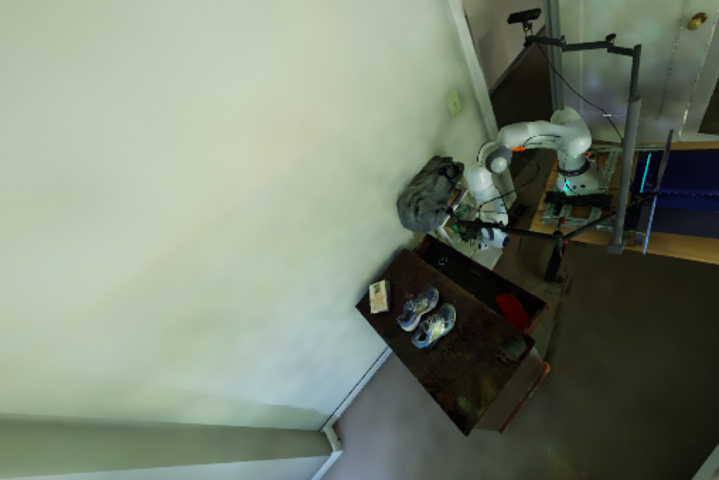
The physical width of the dark grey jacket at pixel (438, 179) comes out to 0.26 m.
Measured end to end, the dark grey jacket at pixel (438, 179) is approximately 0.49 m.
From the viewpoint of this photo, the dark grey jacket at pixel (438, 179) is 1.57 m away.
The distance between the camera and the dark blue rectangular slab at pixel (712, 181) comes out to 0.99 m.
